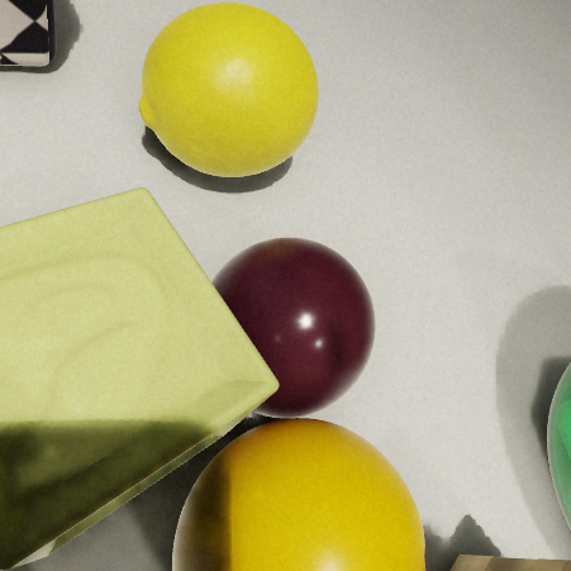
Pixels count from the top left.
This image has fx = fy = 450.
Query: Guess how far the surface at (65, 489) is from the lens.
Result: I'd estimate 0.075m.
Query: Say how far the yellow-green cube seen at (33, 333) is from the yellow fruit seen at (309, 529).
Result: I'd say 0.062m.
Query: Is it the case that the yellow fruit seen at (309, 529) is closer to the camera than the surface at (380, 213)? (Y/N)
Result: Y
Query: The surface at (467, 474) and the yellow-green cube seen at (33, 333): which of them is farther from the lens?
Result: Probably the surface at (467, 474).
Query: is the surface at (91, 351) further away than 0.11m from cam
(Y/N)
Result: N
